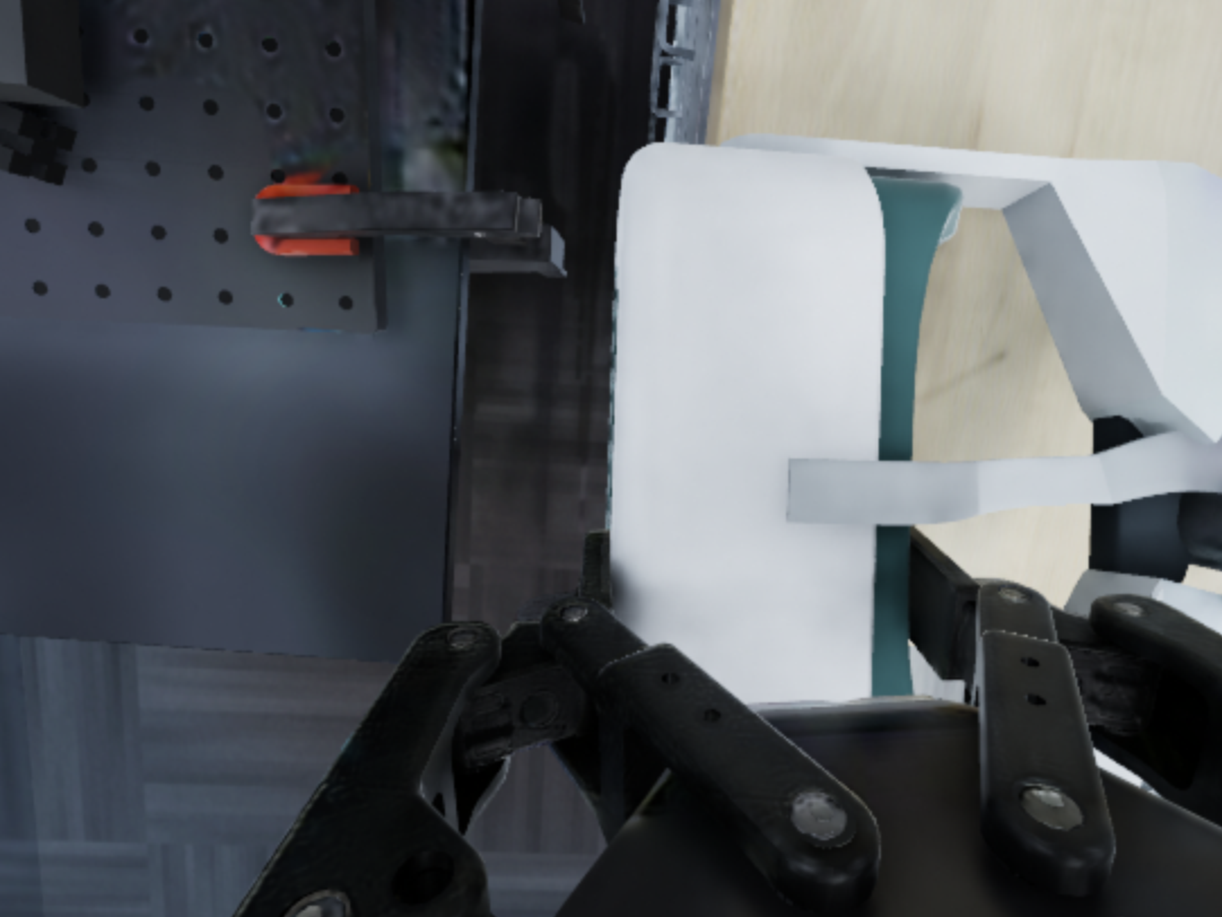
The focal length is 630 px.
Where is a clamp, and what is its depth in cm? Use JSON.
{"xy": [509, 229], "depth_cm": 24.5}
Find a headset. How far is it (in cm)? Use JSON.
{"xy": [787, 590], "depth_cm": 13.7}
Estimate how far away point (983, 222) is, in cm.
27.2
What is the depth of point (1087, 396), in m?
0.194
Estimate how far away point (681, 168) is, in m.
0.140
